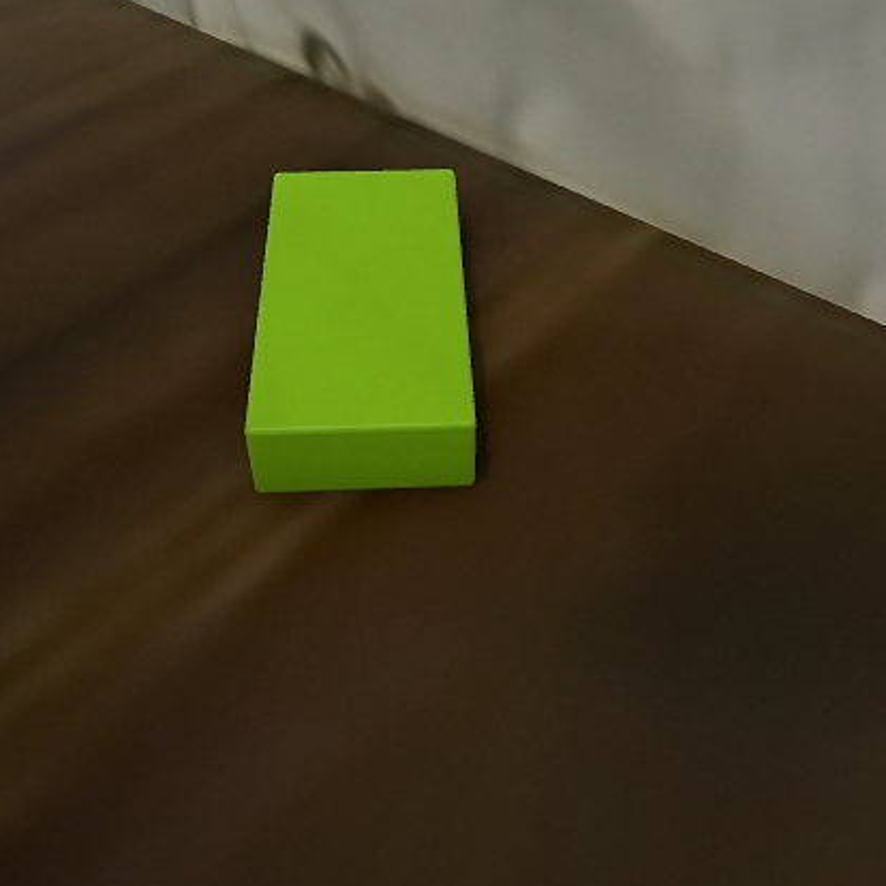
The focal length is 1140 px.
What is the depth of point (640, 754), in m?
0.12
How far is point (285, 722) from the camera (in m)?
0.12
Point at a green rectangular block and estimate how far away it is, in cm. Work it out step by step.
Location: (367, 315)
Edge pixels: (257, 332), (468, 328)
Span in pixels = sqrt((468 - 257)^2 + (332 - 328)^2) = 211 px
Actual span ≈ 2.7 cm
Distance from the camera = focal length * actual span / span in pixels = 1140 * 2.7 / 211 = 14.6 cm
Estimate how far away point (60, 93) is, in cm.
20.9
